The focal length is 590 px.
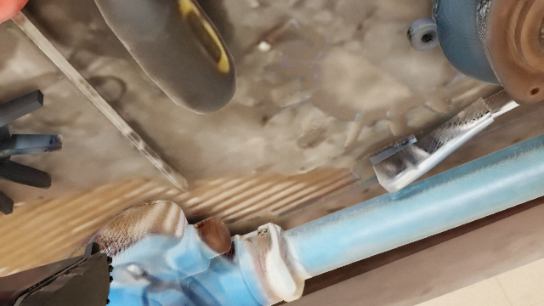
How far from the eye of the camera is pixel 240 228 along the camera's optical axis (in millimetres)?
329

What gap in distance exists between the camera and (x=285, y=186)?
0.308 m

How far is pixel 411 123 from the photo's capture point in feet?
0.950

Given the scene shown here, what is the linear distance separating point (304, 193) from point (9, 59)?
0.160 metres

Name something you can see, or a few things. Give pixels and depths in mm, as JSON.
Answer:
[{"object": "red-orange screwdriver", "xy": [17, 15], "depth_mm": 193}, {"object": "black fan impeller", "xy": [39, 180], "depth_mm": 260}]

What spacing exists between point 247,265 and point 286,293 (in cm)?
2.4

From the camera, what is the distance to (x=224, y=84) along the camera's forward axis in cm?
21.7

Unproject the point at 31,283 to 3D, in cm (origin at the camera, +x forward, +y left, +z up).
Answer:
(8.4, 3.4, -1.9)

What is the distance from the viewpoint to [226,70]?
0.709 feet

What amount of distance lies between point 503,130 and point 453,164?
3.2 centimetres

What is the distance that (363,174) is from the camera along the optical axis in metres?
0.313

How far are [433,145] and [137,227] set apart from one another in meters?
0.148

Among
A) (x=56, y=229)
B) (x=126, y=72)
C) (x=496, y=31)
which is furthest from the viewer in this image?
(x=56, y=229)

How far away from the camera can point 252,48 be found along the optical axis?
236 mm

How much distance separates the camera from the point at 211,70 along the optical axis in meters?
0.210

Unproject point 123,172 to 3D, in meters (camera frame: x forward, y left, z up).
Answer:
(0.276, 0.069, -0.009)

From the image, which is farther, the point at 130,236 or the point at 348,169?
the point at 348,169

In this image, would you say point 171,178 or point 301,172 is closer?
point 171,178
